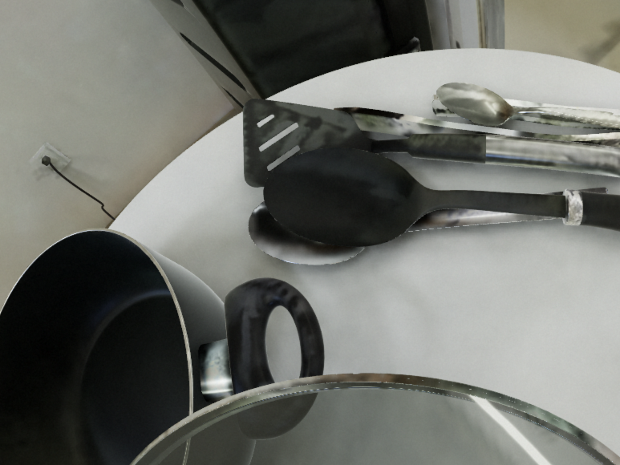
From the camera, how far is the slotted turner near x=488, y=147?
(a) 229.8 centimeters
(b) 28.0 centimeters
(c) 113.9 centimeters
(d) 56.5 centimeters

(b) 28.0 centimeters

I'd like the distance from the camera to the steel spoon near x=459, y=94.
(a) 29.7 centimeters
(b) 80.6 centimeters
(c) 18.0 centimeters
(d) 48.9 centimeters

(a) 29.7 centimeters

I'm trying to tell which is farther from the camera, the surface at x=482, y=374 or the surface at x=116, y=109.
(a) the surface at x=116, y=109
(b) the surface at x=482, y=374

(a) the surface at x=116, y=109

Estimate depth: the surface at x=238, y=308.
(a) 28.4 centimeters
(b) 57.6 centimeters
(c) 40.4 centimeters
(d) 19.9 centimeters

(d) 19.9 centimeters

